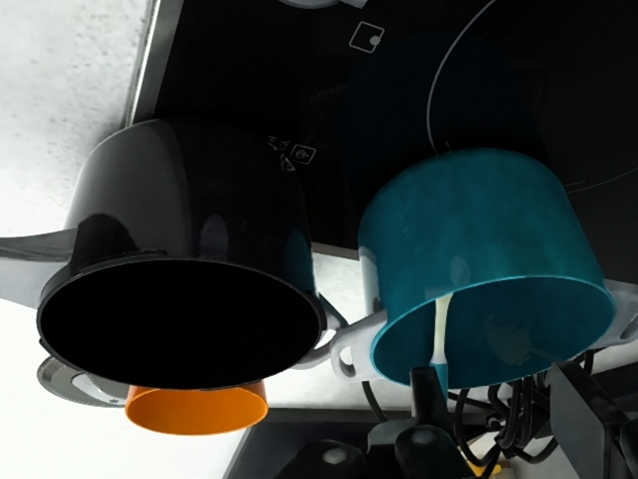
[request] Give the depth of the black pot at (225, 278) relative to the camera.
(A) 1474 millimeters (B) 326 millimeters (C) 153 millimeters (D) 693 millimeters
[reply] B
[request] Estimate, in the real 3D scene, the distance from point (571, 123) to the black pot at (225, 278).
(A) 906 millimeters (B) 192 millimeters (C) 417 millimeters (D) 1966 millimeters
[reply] B
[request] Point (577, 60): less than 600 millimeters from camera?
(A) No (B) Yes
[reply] B
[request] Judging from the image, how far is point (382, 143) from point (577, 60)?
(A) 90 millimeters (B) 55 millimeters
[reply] A
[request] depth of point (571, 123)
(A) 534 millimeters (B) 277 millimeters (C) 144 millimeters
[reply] B
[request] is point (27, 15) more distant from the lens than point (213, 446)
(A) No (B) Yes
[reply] A
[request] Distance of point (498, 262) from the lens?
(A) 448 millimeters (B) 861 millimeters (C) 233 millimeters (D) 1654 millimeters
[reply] C
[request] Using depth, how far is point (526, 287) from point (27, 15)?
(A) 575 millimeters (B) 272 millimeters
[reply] B
